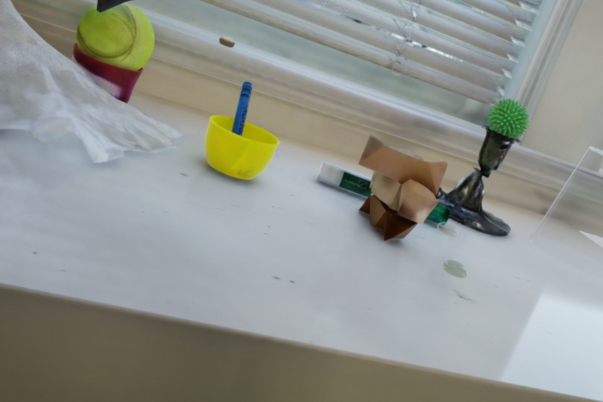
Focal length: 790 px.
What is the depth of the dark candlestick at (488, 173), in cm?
75.0
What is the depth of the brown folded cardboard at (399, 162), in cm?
59.2
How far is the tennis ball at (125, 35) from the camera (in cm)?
60.8
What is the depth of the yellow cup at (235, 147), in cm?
59.8
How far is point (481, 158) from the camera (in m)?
0.767
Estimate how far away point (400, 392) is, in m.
0.403
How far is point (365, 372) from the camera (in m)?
0.393
